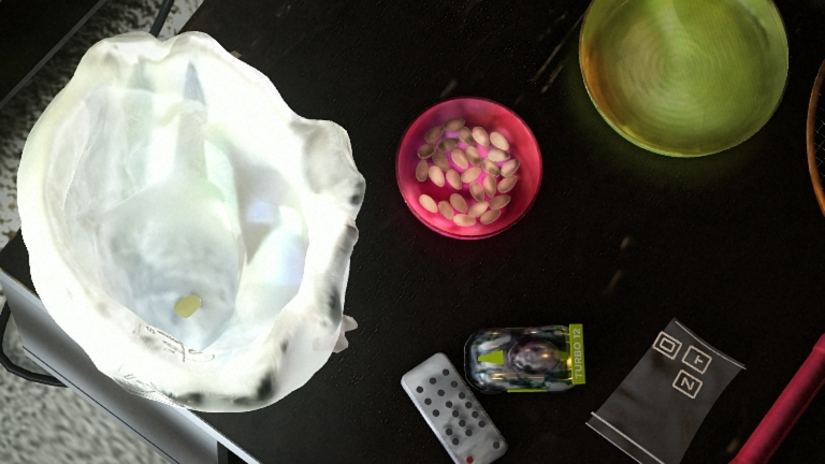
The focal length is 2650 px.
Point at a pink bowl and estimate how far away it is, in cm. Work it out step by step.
Location: (439, 113)
Opposite edges: (395, 167), (542, 167)
Apparent size = 542 - 395 = 147 px
True size ≈ 12.3 cm
Depth = focal length * true size / apparent size = 2650 * 12.3 / 147 = 221.7 cm
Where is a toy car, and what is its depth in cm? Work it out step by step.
Location: (498, 372)
Opposite edges: (465, 362), (584, 357)
Apparent size = sqrt((584 - 465)^2 + (362 - 357)^2) = 119 px
True size ≈ 9.8 cm
Depth = focal length * true size / apparent size = 2650 * 9.8 / 119 = 218.2 cm
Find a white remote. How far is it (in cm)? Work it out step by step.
Location: (432, 381)
Opposite edges: (432, 429), (476, 398)
Apparent size = sqrt((476 - 432)^2 + (429 - 398)^2) = 54 px
True size ≈ 4.5 cm
Depth = focal length * true size / apparent size = 2650 * 4.5 / 54 = 220.8 cm
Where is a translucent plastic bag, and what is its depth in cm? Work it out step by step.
Location: (633, 412)
Opposite edges: (625, 452), (704, 340)
Apparent size = sqrt((704 - 625)^2 + (452 - 340)^2) = 137 px
True size ≈ 11.6 cm
Depth = focal length * true size / apparent size = 2650 * 11.6 / 137 = 224.4 cm
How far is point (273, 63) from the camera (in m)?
2.248
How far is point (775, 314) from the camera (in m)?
2.224
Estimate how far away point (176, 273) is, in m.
2.172
